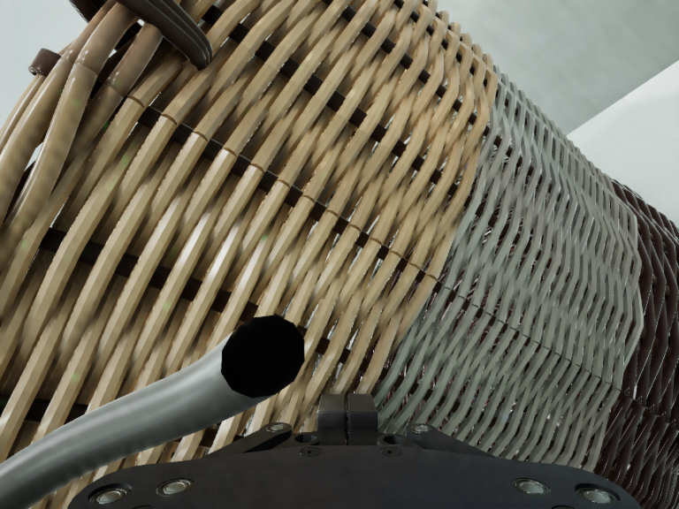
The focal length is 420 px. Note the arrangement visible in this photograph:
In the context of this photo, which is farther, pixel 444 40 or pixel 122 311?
pixel 444 40

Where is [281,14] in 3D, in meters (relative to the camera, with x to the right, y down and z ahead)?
(-0.019, -0.081, 0.142)

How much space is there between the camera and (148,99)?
0.110 meters

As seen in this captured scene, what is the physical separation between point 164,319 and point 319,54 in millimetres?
100

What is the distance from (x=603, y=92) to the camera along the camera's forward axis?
51.4 cm

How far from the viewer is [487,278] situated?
16.6 centimetres

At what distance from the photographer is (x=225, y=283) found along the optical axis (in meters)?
0.124

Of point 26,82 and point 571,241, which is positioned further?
point 26,82

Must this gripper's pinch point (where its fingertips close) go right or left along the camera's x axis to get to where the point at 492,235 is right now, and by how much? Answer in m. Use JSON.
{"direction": "right", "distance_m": 0.061}

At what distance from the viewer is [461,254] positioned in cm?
16.1

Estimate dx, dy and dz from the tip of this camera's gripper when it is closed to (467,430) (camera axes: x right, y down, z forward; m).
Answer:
(0.046, 0.013, 0.025)

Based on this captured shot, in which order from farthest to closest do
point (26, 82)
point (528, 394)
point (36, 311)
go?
point (26, 82) > point (528, 394) > point (36, 311)

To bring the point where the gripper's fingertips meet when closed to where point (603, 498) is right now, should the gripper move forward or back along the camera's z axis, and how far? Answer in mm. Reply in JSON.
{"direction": "back", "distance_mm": 67}

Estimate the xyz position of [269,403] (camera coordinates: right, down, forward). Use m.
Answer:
(-0.022, 0.046, 0.129)

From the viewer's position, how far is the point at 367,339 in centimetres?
14.0

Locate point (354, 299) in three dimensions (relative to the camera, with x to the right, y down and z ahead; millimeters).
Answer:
(5, 15, 140)

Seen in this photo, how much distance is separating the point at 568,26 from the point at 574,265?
0.401m

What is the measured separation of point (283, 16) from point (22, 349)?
0.125 m

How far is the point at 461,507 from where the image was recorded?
6.4cm

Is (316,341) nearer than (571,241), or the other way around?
(316,341)

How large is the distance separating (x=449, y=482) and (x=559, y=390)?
0.433 feet

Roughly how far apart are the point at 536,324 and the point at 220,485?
0.146 m

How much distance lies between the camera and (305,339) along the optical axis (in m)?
0.132

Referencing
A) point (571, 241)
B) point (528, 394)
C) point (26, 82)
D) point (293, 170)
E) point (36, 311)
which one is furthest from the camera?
point (26, 82)

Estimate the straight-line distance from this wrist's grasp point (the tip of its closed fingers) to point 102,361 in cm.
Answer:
7.3

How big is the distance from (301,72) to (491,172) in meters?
0.094

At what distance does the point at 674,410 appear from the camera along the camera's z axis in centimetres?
20.9
